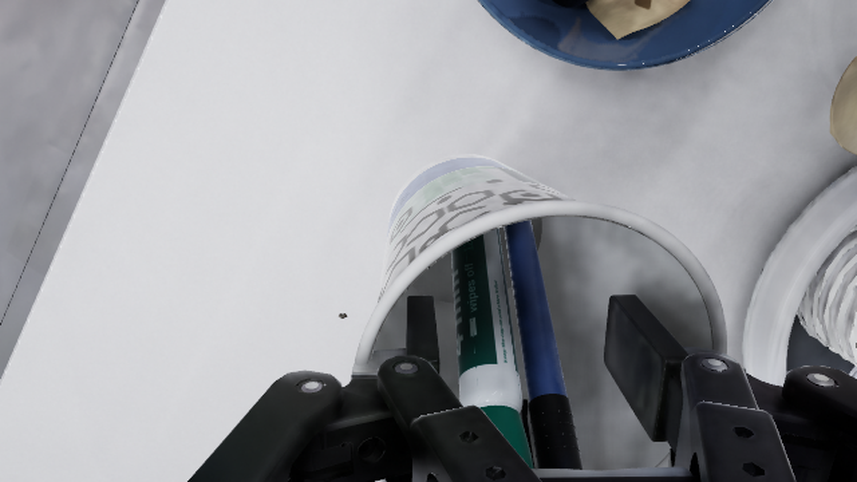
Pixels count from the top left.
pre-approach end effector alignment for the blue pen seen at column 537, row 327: Right 0.008 meters; down 0.005 meters.
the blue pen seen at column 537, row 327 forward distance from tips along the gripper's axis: 0.009 meters.
